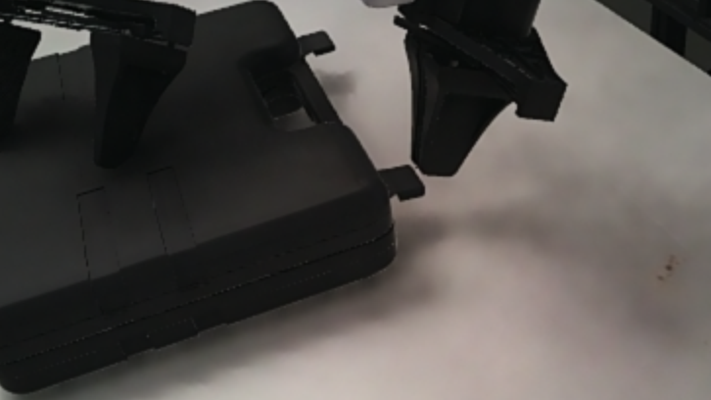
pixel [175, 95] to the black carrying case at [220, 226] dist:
14.2 centimetres
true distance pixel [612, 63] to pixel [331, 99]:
19.9 centimetres
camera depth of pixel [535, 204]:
52.3 centimetres
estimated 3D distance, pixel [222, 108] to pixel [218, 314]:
13.7 centimetres
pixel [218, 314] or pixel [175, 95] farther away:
Pixel [175, 95]
